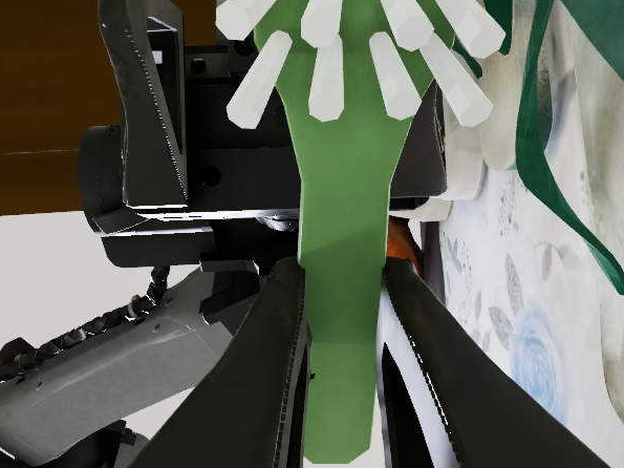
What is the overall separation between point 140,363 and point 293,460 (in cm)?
26.7

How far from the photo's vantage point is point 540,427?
51 millimetres

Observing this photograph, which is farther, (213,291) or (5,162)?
(5,162)

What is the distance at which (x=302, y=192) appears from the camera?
0.262ft

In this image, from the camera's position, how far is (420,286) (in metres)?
0.080

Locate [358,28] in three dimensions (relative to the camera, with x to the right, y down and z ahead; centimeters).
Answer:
(0.6, -2.5, 6.6)

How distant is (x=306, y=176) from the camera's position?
77 mm

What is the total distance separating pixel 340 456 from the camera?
0.382ft

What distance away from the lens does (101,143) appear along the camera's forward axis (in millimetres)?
258

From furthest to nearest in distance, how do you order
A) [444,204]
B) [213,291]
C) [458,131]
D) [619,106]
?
1. [444,204]
2. [458,131]
3. [213,291]
4. [619,106]

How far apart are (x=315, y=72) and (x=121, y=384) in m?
0.314

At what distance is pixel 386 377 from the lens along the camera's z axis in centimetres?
8.4

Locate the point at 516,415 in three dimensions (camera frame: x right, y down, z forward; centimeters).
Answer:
(2.0, 1.7, 5.2)

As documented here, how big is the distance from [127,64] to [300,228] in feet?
0.190

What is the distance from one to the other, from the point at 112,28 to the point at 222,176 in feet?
0.244

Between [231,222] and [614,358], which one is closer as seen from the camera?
[614,358]

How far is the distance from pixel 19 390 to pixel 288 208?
0.874 feet

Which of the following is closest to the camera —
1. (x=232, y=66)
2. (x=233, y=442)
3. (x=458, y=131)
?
(x=233, y=442)

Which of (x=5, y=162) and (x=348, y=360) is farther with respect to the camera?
(x=5, y=162)

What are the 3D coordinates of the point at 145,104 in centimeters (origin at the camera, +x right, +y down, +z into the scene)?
(-3.8, -3.0, 12.4)

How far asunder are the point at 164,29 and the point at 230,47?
25mm

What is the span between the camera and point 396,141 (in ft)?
0.243

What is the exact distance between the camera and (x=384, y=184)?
0.078m
